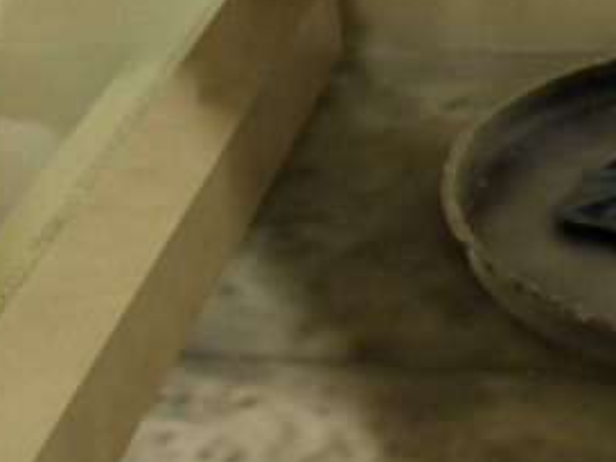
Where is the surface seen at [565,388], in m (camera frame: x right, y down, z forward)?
(0.099, 0.061, 0.657)

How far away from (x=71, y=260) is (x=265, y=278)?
4.04 inches

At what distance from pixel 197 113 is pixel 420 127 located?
0.132 m

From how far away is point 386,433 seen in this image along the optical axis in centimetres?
64.4

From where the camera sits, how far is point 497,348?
2.249 ft

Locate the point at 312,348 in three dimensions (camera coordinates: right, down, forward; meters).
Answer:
(0.002, 0.048, 0.699)

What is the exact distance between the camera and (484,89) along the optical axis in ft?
2.922

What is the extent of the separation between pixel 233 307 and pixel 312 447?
10.8 cm

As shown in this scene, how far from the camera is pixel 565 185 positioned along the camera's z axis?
2.591ft

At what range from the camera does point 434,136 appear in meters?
0.850

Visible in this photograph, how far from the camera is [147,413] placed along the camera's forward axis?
67.1 centimetres

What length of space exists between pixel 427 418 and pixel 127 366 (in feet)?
0.380

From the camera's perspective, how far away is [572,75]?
83.7 cm

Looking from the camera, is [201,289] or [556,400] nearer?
[556,400]

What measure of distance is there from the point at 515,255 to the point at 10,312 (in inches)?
8.78

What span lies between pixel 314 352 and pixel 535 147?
0.625ft

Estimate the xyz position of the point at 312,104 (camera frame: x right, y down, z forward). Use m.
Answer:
(0.002, -0.066, 0.891)

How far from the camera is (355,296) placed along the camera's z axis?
730 millimetres

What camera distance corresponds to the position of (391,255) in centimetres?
75.5
